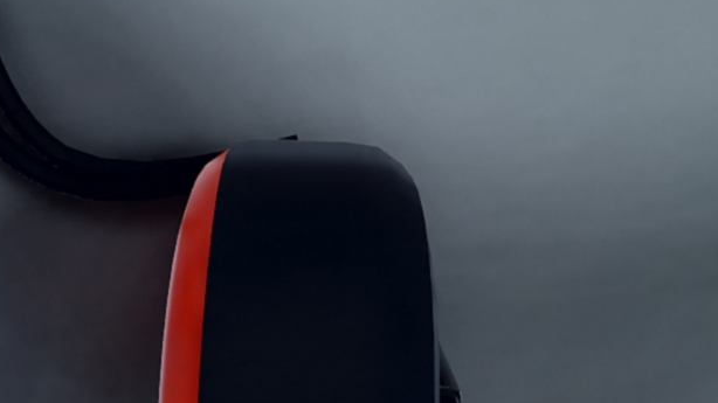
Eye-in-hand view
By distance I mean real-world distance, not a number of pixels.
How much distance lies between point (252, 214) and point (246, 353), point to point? The distance separating point (252, 214) and point (246, 353) is roughly 0.020 m.
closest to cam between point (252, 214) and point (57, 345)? Comparing how far point (252, 214) and point (57, 345) are from the camera, the nearer is point (252, 214).
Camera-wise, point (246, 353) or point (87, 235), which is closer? Between point (246, 353) and point (87, 235), the lens is nearest to point (246, 353).
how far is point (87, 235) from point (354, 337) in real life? The estimated distance from point (87, 235) to point (354, 337) is 0.090 m.
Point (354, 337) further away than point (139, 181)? No.
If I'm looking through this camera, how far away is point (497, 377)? From the look of it, point (497, 377) is 0.195 m from the camera.
